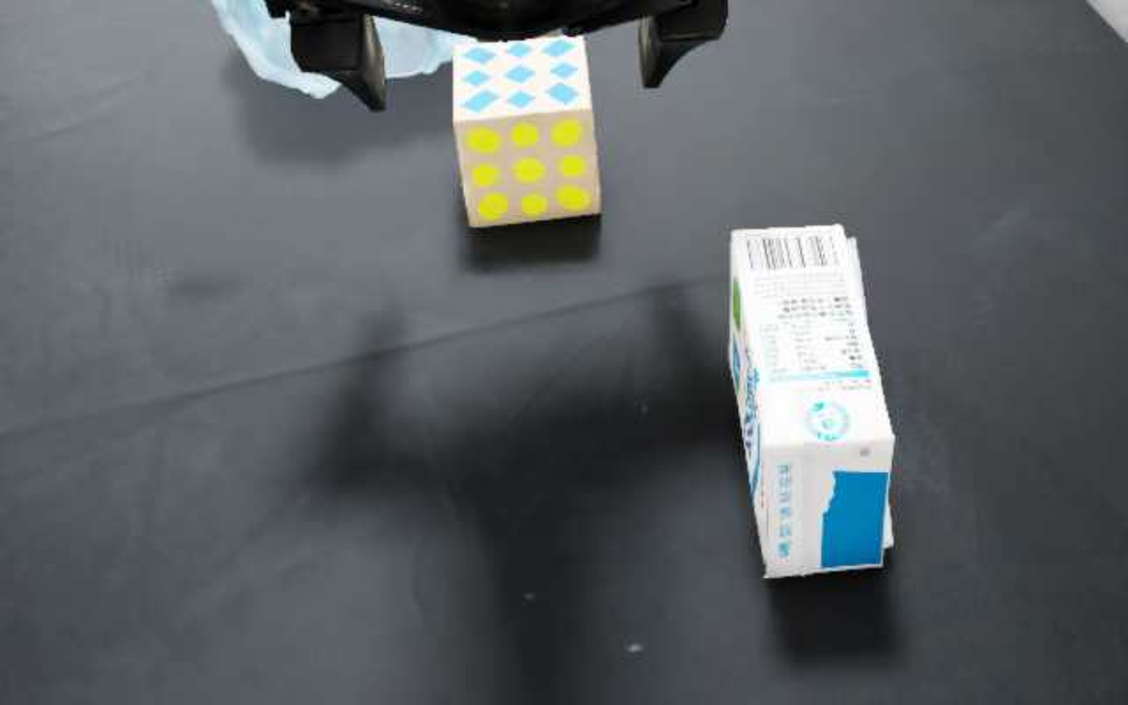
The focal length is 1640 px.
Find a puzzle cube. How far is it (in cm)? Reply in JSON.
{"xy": [538, 168], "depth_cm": 67.9}
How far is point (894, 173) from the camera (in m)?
0.709
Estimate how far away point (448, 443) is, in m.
0.608
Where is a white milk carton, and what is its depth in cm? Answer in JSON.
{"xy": [811, 326], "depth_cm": 54.6}
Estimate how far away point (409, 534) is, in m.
0.576
